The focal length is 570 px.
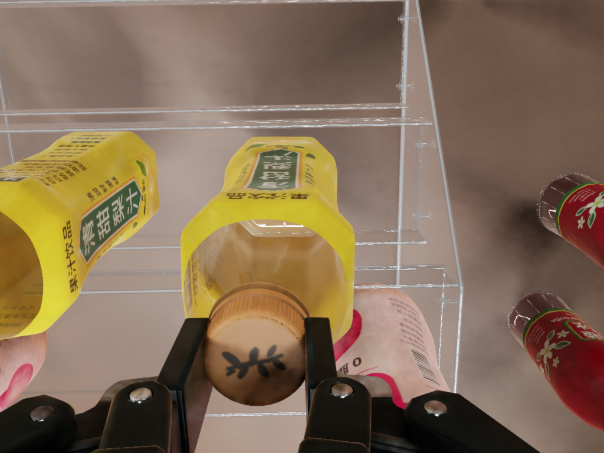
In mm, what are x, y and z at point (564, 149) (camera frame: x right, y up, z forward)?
(205, 60, 447)

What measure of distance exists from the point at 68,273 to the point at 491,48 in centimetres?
34.2

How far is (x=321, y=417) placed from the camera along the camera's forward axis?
0.108 metres

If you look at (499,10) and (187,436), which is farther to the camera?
(499,10)

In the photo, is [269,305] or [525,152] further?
[525,152]

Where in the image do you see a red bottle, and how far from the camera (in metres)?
(565, 349), 0.394 metres

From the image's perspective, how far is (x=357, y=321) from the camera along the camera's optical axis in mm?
270

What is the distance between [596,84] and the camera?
433mm

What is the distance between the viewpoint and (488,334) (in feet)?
1.615

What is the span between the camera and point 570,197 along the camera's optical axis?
1.352ft

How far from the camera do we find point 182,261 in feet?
0.646

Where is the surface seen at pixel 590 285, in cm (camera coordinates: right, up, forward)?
(24.2, -5.0, 48.0)

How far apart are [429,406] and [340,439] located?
2.1 cm

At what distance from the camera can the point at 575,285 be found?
0.480 meters

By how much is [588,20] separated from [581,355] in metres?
0.242

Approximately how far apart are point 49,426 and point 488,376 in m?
0.460

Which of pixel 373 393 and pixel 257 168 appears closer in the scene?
pixel 373 393

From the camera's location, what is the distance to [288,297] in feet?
0.530
